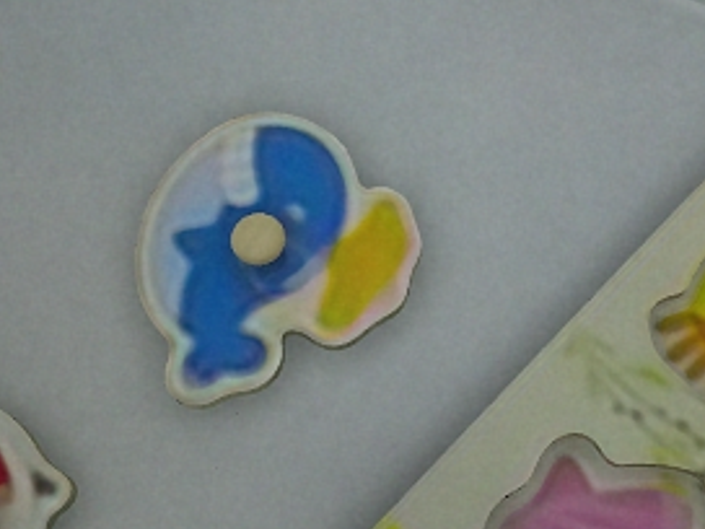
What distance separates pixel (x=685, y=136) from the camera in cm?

Roughly 26.3cm

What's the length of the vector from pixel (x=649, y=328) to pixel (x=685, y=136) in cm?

Roughly 5.4cm

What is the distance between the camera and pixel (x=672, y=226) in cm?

Roughly 24.7cm

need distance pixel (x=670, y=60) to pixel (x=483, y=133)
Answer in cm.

Roughly 5.5cm

